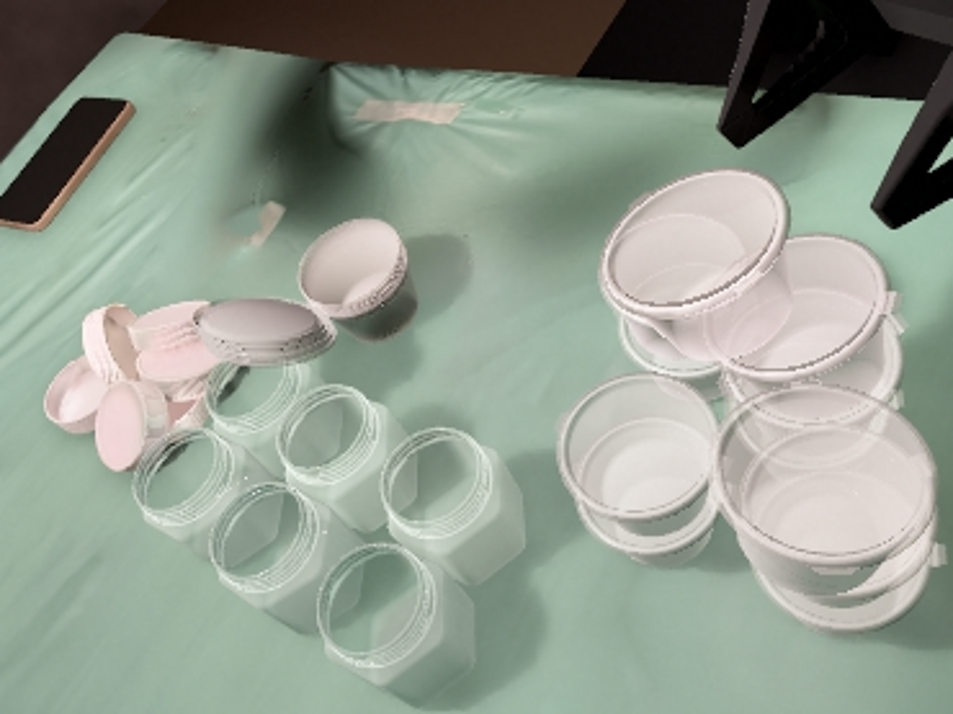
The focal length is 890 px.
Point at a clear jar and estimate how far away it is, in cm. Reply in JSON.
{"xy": [421, 491], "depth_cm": 48.0}
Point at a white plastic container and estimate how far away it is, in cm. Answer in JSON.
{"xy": [660, 251], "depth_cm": 33.5}
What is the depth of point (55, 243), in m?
0.756
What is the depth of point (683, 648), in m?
0.411
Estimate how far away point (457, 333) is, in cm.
56.2
